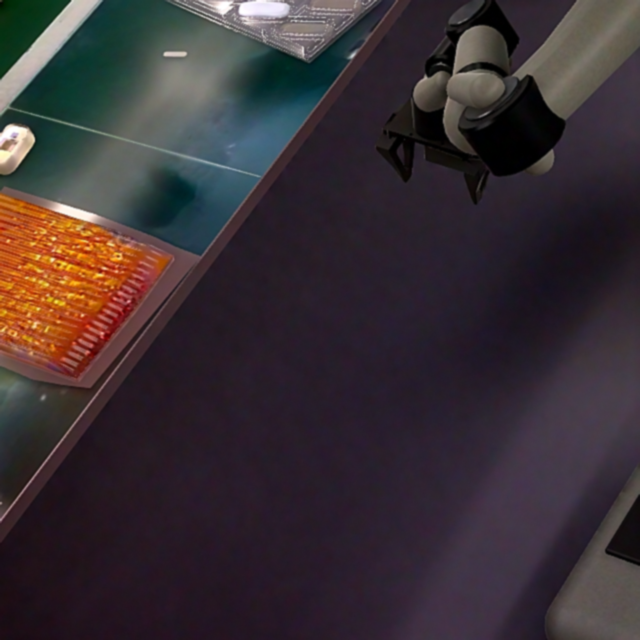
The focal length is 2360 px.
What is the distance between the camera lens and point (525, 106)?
223.2cm

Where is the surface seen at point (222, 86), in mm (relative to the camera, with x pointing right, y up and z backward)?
(-129, 310, -3128)

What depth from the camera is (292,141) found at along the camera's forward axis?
9.971ft

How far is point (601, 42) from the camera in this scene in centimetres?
227.5

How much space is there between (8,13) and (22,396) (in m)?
0.750

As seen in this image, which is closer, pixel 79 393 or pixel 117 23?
pixel 79 393

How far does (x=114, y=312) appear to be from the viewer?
282.8 cm

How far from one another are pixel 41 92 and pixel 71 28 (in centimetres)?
13.6

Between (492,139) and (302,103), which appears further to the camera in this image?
(302,103)

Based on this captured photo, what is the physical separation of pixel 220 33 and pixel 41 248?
1.537ft

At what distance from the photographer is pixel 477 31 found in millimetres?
2474

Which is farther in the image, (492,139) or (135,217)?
(135,217)

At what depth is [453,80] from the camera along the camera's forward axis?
232.1 centimetres

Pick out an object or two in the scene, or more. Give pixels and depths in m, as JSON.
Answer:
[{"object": "grey metal rail", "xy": [47, 50], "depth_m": 3.221}]

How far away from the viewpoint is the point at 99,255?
2.896 meters

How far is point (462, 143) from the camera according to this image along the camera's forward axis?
2.327 metres

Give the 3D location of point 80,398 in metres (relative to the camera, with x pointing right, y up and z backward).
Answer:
(-0.280, -0.092, -2.752)

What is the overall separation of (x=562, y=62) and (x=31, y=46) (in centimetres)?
116.2
